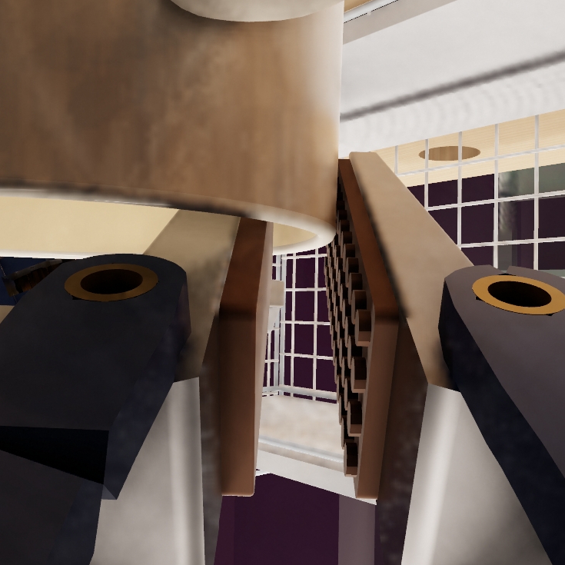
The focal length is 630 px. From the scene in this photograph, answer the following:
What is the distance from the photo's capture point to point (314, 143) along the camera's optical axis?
0.071 m

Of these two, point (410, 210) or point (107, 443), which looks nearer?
point (107, 443)

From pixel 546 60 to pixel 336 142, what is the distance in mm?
245

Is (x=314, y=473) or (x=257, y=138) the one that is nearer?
(x=257, y=138)

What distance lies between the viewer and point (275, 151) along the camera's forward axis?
0.211 feet

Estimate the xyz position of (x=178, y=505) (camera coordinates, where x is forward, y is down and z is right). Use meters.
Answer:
(0.044, 0.015, -0.007)

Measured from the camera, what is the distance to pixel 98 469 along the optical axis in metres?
0.028

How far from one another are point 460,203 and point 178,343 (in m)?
0.377

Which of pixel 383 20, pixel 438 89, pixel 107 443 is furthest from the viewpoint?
pixel 438 89

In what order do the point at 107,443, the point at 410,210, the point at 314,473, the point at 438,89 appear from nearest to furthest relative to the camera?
the point at 107,443, the point at 410,210, the point at 314,473, the point at 438,89

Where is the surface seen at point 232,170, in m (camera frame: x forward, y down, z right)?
(0.060, -0.011, -0.005)

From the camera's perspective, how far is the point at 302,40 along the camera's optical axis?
0.224ft

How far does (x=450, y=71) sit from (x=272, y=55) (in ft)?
0.851

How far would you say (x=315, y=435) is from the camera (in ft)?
1.122

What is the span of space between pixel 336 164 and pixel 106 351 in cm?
5.4

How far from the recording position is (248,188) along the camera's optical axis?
0.061 meters

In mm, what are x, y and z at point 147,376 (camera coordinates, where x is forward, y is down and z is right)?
(33, 5, -7)

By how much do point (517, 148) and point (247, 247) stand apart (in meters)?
0.470

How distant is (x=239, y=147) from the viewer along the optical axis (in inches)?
2.38

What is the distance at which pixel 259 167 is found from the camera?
0.063 metres

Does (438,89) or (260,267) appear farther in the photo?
(438,89)

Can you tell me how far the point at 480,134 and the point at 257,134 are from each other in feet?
1.386

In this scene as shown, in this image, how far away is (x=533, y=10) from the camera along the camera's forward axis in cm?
23.8
